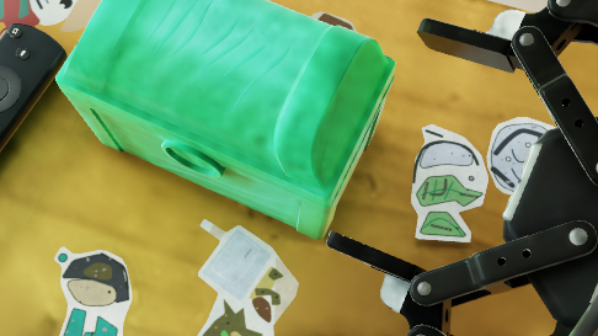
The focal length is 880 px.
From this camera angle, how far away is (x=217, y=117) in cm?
37.2

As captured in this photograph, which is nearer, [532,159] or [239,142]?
[532,159]

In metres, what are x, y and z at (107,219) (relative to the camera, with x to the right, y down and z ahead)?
(-0.098, 0.027, 0.450)

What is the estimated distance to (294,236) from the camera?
0.446 m

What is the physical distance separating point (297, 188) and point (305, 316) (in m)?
0.080

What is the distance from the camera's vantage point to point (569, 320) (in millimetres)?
301

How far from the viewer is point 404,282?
32.7 cm

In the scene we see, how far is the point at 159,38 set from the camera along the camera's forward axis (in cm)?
37.7

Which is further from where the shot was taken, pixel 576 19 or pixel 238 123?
pixel 238 123

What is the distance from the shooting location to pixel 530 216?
31.3cm

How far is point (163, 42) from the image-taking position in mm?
376

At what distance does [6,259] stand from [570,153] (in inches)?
11.05

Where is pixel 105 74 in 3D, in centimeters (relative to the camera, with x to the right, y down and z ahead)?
(-8.4, -4.0, 38.1)

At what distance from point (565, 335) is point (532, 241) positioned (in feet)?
0.113

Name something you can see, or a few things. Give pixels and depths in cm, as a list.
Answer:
- green treasure chest (267,99): 36.7 cm
- black remote control (1,94): 45.8 cm

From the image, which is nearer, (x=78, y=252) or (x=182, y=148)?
(x=182, y=148)

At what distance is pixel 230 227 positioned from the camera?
0.448 m

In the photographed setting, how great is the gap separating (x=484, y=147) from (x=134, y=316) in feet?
0.656
